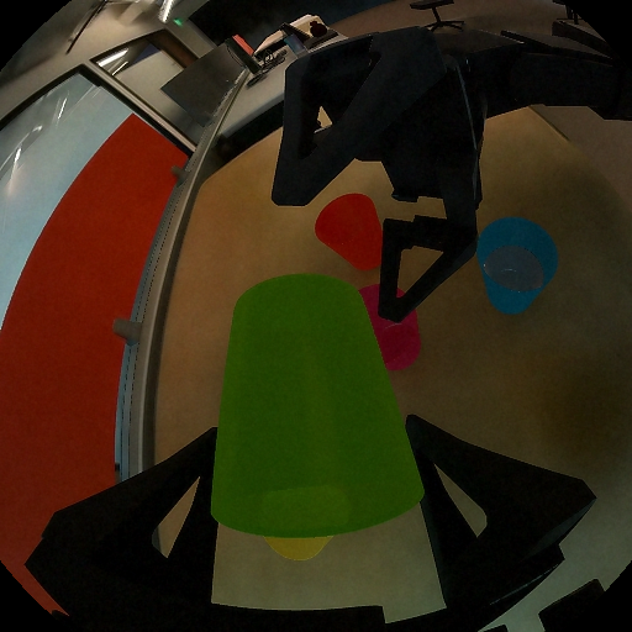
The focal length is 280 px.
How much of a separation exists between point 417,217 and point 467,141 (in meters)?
0.07

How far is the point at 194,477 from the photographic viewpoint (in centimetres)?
7.2

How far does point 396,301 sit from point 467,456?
0.11 m

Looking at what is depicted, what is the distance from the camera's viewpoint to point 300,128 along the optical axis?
79mm

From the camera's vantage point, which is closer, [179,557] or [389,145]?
[179,557]

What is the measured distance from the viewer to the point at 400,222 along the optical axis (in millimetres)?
179

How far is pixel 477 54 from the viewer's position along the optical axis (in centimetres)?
9.7

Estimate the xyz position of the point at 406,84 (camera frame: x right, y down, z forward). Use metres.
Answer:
(0.028, -0.072, 0.061)

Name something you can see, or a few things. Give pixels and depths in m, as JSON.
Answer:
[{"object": "green cup", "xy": [291, 452], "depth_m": 0.064}, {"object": "blue cup", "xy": [505, 242], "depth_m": 0.230}, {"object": "red cup", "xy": [340, 221], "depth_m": 0.354}]

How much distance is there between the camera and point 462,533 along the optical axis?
0.07 meters

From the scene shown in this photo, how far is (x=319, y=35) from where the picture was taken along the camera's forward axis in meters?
1.00

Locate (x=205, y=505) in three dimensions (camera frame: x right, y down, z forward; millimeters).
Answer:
(-40, 69, 78)

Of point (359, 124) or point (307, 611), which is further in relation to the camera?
point (359, 124)

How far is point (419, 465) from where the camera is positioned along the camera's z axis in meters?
0.09

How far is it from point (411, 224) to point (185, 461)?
183mm

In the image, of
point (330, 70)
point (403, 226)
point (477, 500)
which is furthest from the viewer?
point (403, 226)

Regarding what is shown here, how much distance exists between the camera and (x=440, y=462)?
0.07 metres

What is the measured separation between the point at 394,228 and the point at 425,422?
134 millimetres
